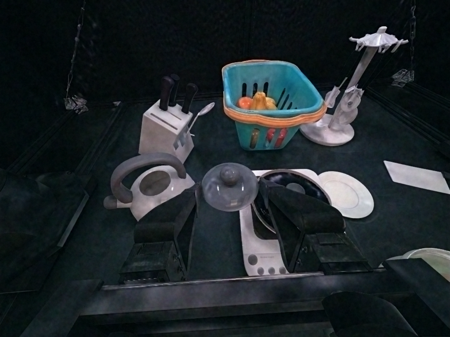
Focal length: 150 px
In the left-right direction, the blue basket at (282, 76) is displaced from the claw by 6.2 inches right.
Of the toy kitchen utensil at (353, 102) and the kettle at (163, 189), the one closer to the gripper's fingertips is the kettle.
Looking down the gripper's axis, the fingertips are behind the blue basket at (282, 76) by 13.5 inches.
In the wrist view, the vertical jog that puts the tool tip in line with the blue basket at (282, 76) is 4.1 inches up.
